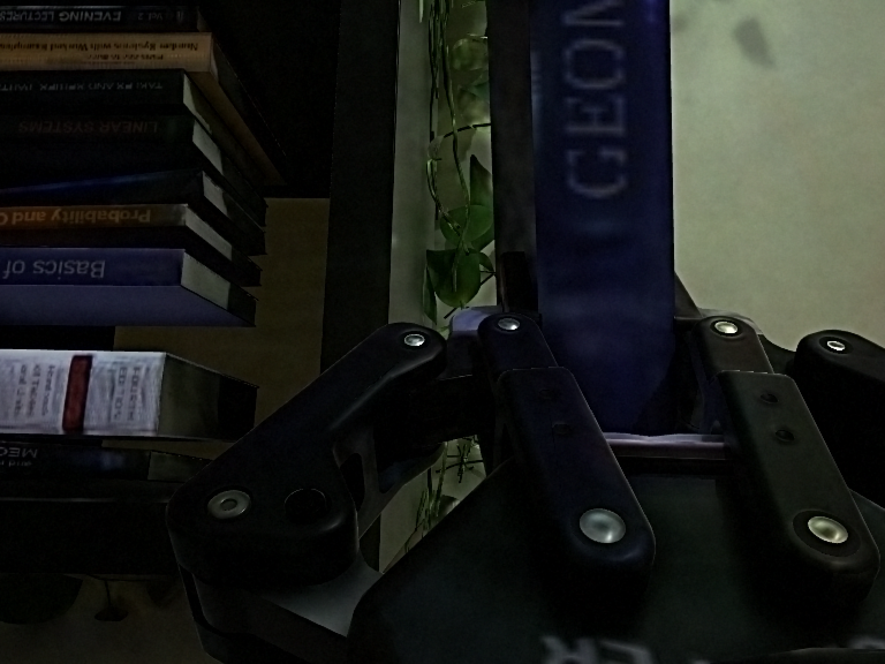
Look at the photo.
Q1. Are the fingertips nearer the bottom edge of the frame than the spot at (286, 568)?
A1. no

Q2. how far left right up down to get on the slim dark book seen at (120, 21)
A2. 265 millimeters left / 36 millimeters up

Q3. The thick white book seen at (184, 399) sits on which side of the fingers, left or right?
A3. left

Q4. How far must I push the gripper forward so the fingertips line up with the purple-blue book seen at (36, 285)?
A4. roughly 218 millimeters

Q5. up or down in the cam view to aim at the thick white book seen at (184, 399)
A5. down

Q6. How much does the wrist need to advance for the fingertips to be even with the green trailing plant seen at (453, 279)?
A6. roughly 382 millimeters

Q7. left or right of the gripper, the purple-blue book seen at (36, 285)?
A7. left

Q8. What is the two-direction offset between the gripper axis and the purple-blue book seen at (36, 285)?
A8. 301 millimeters left / 106 millimeters down

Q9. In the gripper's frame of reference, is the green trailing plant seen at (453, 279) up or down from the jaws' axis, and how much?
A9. 178 millimeters down

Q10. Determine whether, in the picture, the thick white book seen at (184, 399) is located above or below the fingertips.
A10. below

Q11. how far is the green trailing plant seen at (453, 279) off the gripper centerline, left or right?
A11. 44 millimeters left

